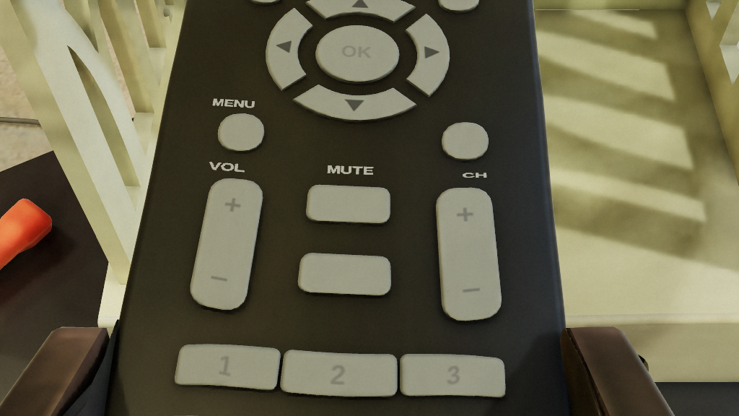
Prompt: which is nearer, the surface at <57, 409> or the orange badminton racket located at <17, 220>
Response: the surface at <57, 409>

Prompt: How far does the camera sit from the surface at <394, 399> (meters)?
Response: Roughly 0.092 meters.

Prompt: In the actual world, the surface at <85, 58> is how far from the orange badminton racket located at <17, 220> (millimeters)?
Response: About 227 millimeters.

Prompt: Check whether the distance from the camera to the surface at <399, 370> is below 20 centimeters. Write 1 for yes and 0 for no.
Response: 1

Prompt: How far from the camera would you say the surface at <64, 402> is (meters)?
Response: That's 0.085 meters.

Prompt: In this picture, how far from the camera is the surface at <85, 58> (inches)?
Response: It's 16.2 inches away.

